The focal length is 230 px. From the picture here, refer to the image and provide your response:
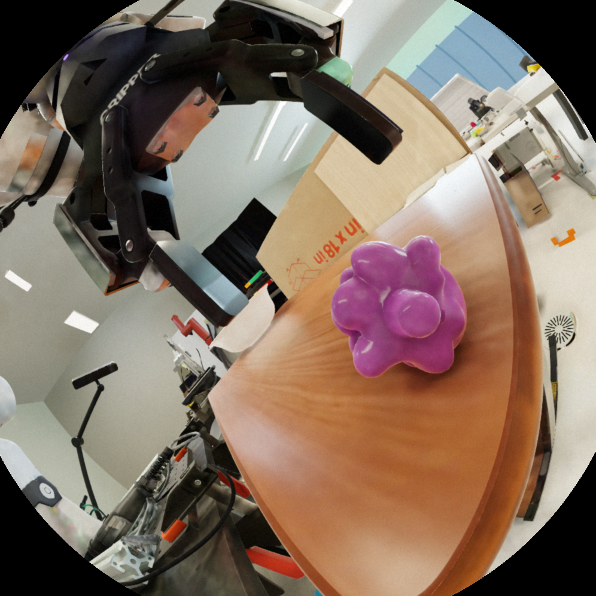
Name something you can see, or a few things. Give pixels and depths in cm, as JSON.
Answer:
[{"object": "grey cable", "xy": [151, 505], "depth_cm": 18.3}]

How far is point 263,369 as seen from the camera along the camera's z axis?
25.1cm

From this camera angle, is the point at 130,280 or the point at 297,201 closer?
the point at 130,280

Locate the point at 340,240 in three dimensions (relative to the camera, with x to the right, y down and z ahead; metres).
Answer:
(0.080, -0.108, 0.425)

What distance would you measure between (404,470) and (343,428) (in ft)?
0.11

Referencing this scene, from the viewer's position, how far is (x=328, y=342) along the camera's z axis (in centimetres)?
15.6

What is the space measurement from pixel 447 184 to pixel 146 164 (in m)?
0.25

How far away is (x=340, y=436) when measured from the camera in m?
0.07

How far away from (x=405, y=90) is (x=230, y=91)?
0.26 m

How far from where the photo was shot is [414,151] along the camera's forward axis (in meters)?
0.23

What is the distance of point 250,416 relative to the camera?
0.16m

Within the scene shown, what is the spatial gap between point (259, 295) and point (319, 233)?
0.589 ft

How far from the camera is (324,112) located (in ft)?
0.21

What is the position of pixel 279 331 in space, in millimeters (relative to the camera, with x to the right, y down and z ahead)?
(-28, 53, 357)

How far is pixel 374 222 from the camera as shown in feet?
1.14

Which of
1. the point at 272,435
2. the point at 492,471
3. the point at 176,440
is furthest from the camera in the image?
the point at 176,440

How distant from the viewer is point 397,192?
0.28 meters

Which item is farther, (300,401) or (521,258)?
(300,401)
